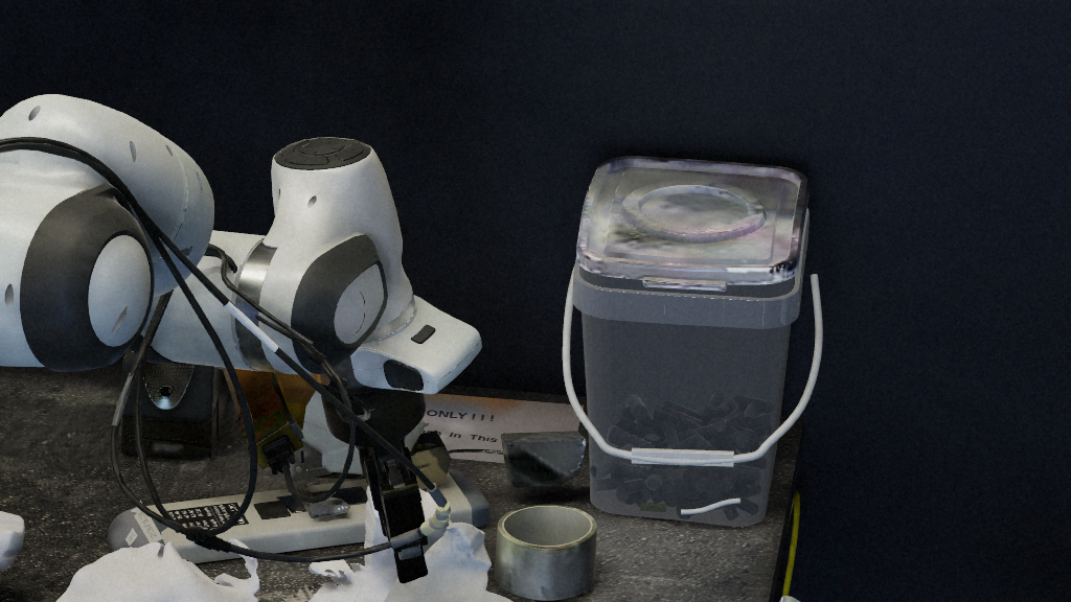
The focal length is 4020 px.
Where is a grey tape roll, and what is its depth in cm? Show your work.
Location: (530, 555)
Edges: (496, 550), (596, 554)
Size in the image = √((596 - 496)² + (554 - 550)²) = 100 px
Real size ≈ 8.3 cm
Depth = focal length × real size / size in the image = 4020 × 8.3 / 100 = 333.7 cm
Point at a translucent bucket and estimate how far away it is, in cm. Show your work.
Location: (660, 397)
Edges: (568, 394), (808, 401)
Size in the image = √((808 - 568)² + (401 - 394)²) = 240 px
Real size ≈ 20.4 cm
Depth = focal length × real size / size in the image = 4020 × 20.4 / 240 = 341.7 cm
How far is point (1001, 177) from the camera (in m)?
3.518
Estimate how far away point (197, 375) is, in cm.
349.2
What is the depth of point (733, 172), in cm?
351.6
